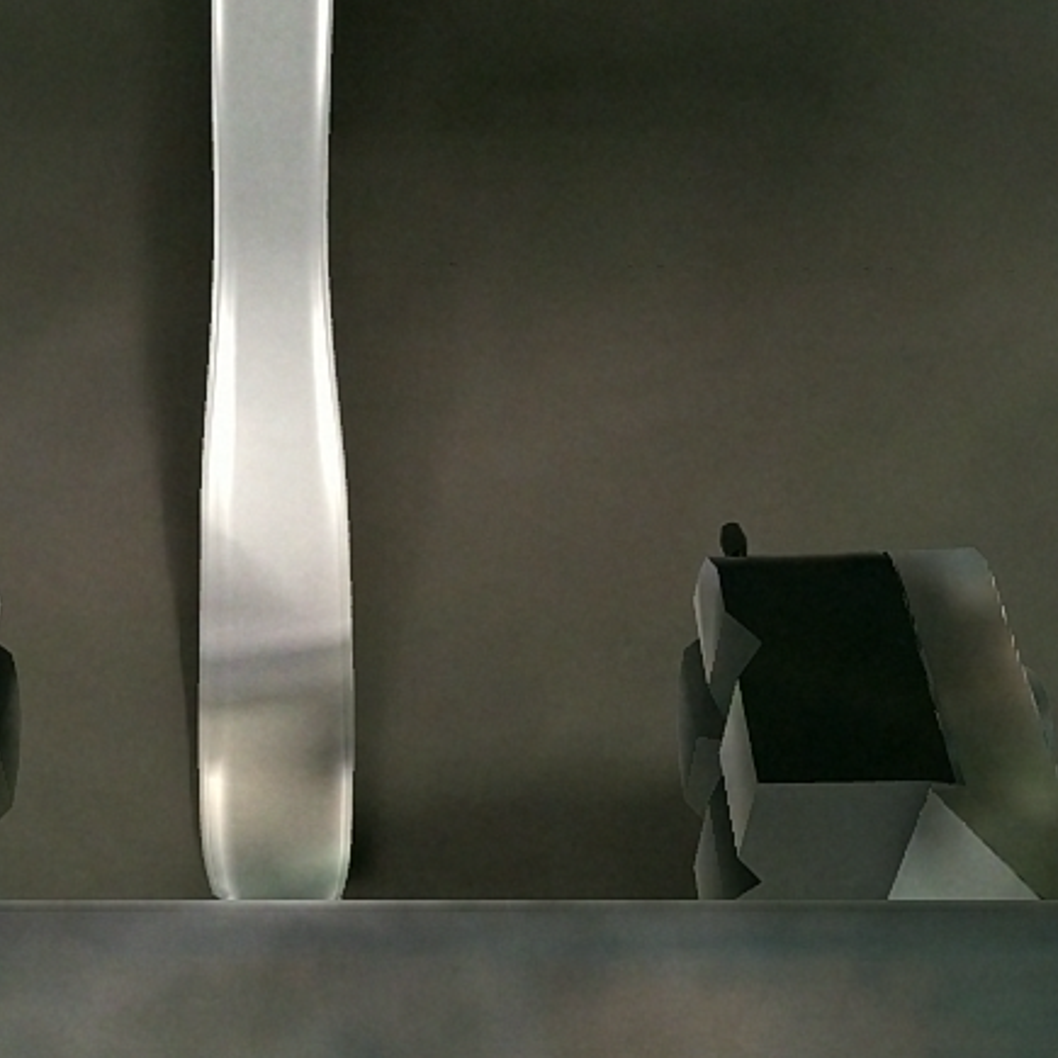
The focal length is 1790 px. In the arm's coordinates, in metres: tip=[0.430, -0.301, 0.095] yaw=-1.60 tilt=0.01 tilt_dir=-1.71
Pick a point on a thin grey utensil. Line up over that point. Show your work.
Thin grey utensil: at (251, 667)
Going straight down, the gripper lands at: (347, 150)
Offset right in the picture ≈ -0.010 m
Offset up in the picture ≈ -0.055 m
Picture right, in the arm's axes = (cos(yaw), sin(yaw)) = (cos(-1.60), sin(-1.60)) = (-0.029, -1.000)
Picture up, in the arm's axes = (-sin(yaw), cos(yaw)) = (1.000, -0.029)
Move = offset right · picture right + offset up · picture up = -0.010 · (-0.029, -1.000) + (-0.055) · (1.000, -0.029) = (-0.055, 0.012) m
Goal = tip + move = (0.430, -0.301) + (-0.055, 0.012) = (0.375, -0.289) m
Length of the move = √((-0.055)² + 0.012²) = 0.056 m
Already lined up (within 0.02 m)? 0.056 ≥ 0.02, so no
